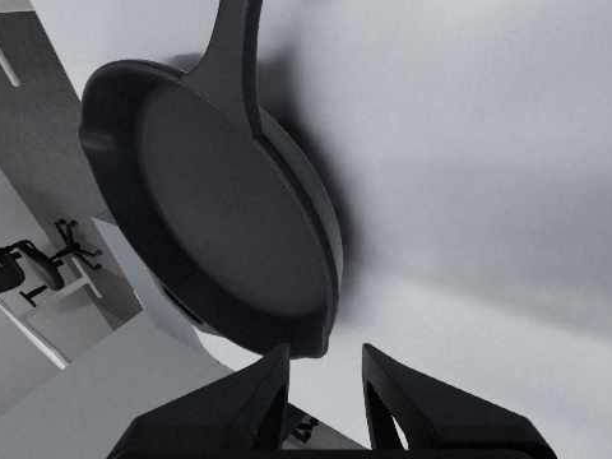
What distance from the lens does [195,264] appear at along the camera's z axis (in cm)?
31.8

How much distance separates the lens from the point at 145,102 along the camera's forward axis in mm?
229

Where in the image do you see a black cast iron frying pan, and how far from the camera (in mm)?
(230, 245), 268 mm

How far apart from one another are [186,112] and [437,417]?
212 mm

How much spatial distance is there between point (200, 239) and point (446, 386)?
9.85 inches

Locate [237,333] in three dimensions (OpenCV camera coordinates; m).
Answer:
(-0.059, 0.090, 0.288)

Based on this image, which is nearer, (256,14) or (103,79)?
(256,14)

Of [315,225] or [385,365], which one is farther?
[315,225]

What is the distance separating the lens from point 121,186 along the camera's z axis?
0.920 feet

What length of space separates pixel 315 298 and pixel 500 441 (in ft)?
0.621

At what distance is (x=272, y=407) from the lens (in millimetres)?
113

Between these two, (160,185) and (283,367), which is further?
(160,185)

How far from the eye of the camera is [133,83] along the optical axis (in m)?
0.202

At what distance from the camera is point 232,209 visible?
24.0 centimetres

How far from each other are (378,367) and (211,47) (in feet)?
0.431

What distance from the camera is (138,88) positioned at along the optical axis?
0.690ft

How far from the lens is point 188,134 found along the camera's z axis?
223mm

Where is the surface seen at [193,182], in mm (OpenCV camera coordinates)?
(-84, -35, 250)
